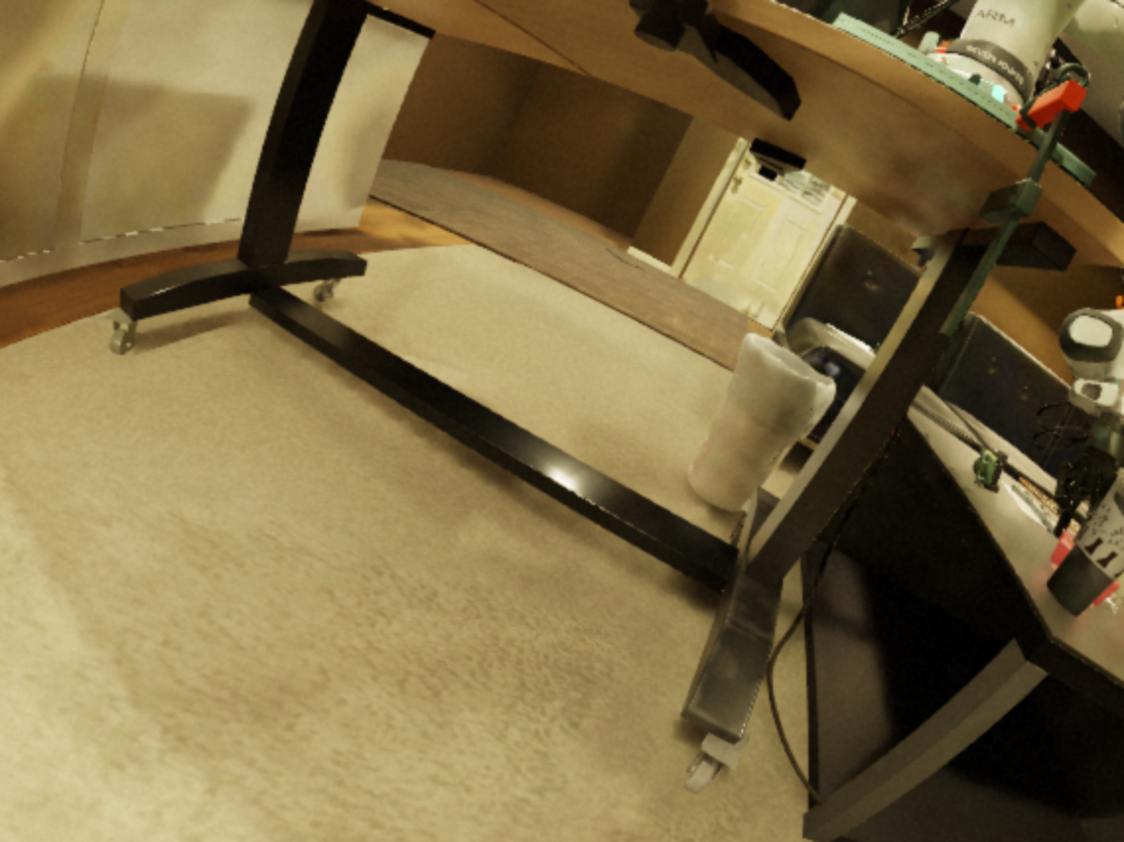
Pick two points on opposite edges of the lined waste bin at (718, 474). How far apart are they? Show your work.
Physical size ~ 37.2 cm
Edges: (719, 506), (795, 355)
Apparent size = sqrt((795 - 719)**2 + (506 - 355)**2) = 169 px
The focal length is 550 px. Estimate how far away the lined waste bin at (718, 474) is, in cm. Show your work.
Depth = focal length * physical size / apparent size = 550 * 37.2 / 169 = 121.1 cm
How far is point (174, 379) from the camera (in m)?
0.712
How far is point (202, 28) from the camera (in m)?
0.762
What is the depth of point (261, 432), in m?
0.729
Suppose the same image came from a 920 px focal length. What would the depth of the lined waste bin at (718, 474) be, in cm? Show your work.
Depth = focal length * physical size / apparent size = 920 * 37.2 / 169 = 202.5 cm
